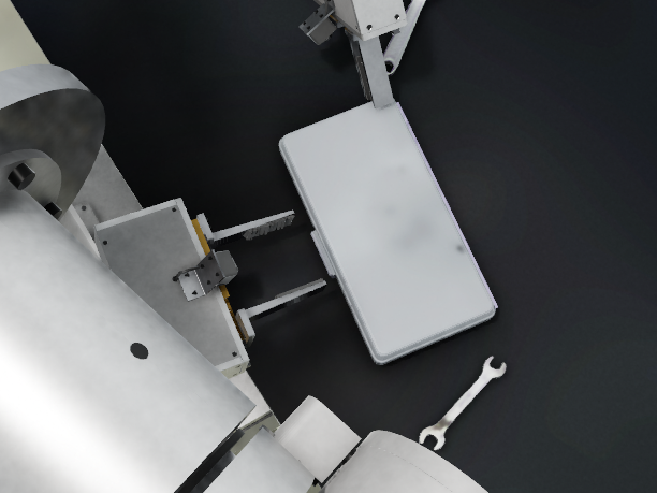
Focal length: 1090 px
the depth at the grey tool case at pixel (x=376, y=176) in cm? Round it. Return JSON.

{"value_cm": 105}

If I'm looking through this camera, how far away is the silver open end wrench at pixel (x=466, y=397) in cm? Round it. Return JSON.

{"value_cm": 102}

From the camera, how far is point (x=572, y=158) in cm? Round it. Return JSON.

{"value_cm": 110}

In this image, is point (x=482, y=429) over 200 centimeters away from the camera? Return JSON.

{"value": false}

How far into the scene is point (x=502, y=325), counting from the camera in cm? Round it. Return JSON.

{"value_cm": 105}

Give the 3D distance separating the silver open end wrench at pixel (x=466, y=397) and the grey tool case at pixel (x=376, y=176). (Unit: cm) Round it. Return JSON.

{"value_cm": 23}

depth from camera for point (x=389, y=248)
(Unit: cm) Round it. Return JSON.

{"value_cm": 103}

